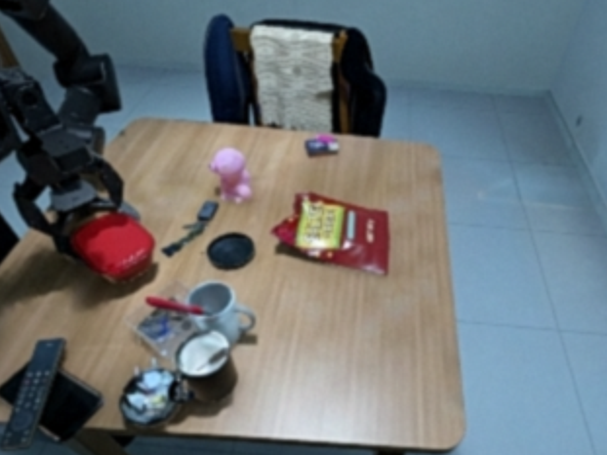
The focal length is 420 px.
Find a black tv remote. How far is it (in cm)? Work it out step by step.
Position in the image: (34, 407)
Opposite edges: (13, 451), (54, 338)
Apparent span = √((54 - 13)² + (451 - 338)²) = 120 px
Physical span ≈ 18.1 cm
Depth = focal length × physical span / apparent span = 420 × 18.1 / 120 = 63.4 cm
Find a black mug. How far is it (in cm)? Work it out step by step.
Position in the image: (188, 352)
Opposite edges: (199, 332), (204, 402)
Apparent span = √((204 - 199)² + (402 - 332)²) = 70 px
Physical span ≈ 11.1 cm
Depth = focal length × physical span / apparent span = 420 × 11.1 / 70 = 66.6 cm
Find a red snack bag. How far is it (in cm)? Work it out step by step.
Position in the image: (362, 243)
Opposite edges: (287, 218), (390, 245)
Apparent span = √((390 - 287)² + (245 - 218)²) = 106 px
Physical span ≈ 22.9 cm
Depth = focal length × physical span / apparent span = 420 × 22.9 / 106 = 90.7 cm
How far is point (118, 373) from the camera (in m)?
0.715
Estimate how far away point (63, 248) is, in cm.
82.3
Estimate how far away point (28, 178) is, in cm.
67.8
